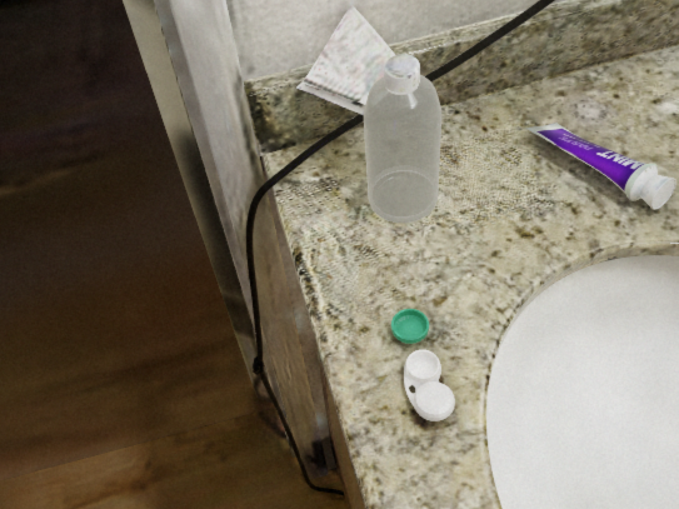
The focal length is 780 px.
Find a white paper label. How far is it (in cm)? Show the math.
Pixel: (353, 39)
Edges: (333, 93), (373, 29)
Span in pixels = √((373 - 333)² + (93 - 29)²) = 75 px
Physical span ≈ 6.7 cm
Depth = focal length × physical span / span in pixels = 780 × 6.7 / 75 = 69.7 cm
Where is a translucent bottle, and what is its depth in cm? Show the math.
Pixel: (412, 158)
Edges: (365, 148), (440, 148)
Span in pixels = 440 - 365 = 75 px
Physical span ≈ 6.4 cm
Depth = focal length × physical span / span in pixels = 780 × 6.4 / 75 = 66.6 cm
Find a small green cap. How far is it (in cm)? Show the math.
Pixel: (413, 322)
Edges: (391, 326), (428, 326)
Span in pixels = 428 - 391 = 37 px
Physical span ≈ 3.1 cm
Depth = focal length × physical span / span in pixels = 780 × 3.1 / 37 = 65.4 cm
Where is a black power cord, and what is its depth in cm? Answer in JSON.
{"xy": [344, 128], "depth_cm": 73.1}
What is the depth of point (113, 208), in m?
2.053
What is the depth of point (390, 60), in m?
0.627
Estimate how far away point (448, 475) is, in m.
0.590
